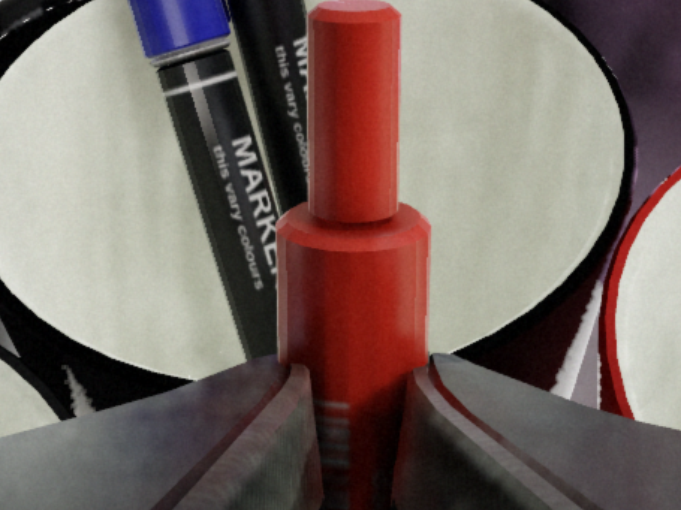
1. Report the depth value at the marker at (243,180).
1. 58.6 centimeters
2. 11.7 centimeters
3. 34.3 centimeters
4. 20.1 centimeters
4
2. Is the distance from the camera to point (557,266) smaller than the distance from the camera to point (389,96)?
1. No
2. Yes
1
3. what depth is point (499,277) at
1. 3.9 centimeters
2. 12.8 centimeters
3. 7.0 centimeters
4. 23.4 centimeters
4
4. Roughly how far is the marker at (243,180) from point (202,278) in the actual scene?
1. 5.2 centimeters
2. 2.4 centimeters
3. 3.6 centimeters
1
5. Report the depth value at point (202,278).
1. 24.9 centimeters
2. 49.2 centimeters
1
